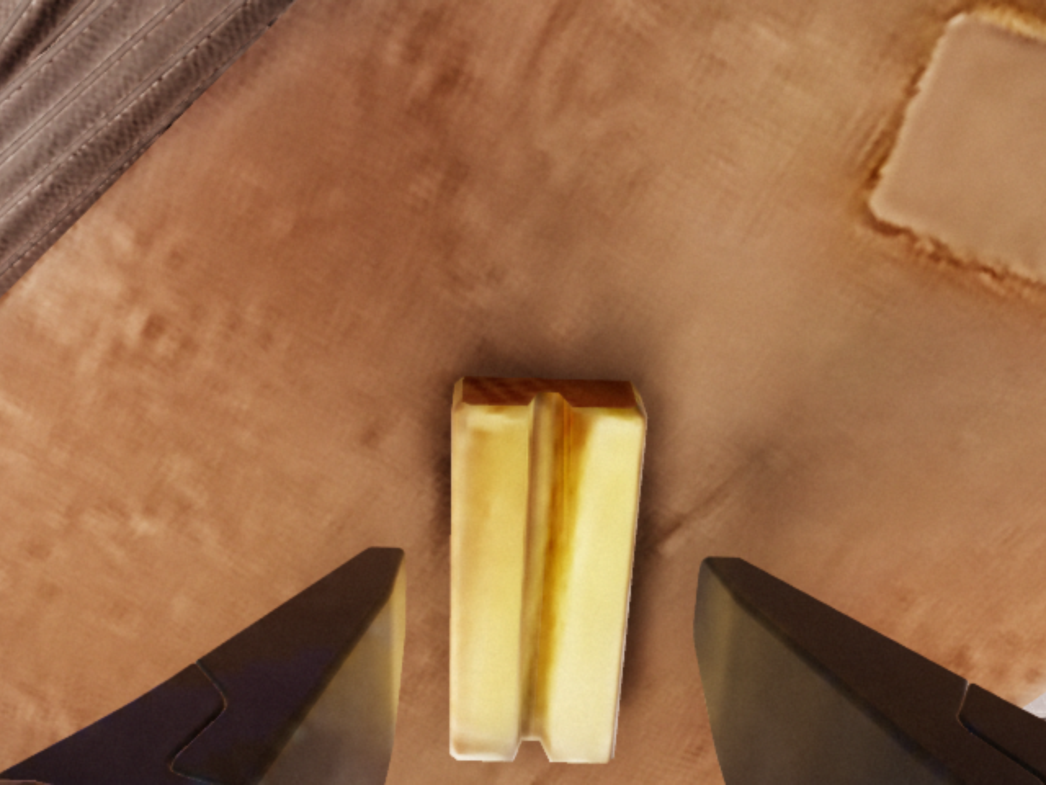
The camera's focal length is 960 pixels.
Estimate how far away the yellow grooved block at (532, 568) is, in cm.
10.6
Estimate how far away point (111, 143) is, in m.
0.12
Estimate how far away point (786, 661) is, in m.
0.08
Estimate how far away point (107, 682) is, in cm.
12.5
